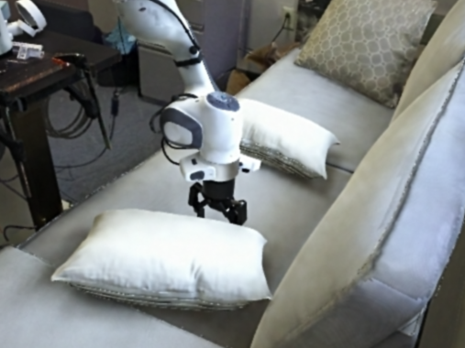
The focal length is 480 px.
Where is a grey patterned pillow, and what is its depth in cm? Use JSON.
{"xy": [363, 43], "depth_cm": 195.6}
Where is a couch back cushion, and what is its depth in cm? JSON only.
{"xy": [425, 167], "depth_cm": 81.9}
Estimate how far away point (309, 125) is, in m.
1.492
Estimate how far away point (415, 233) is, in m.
0.687
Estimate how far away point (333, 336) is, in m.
0.695
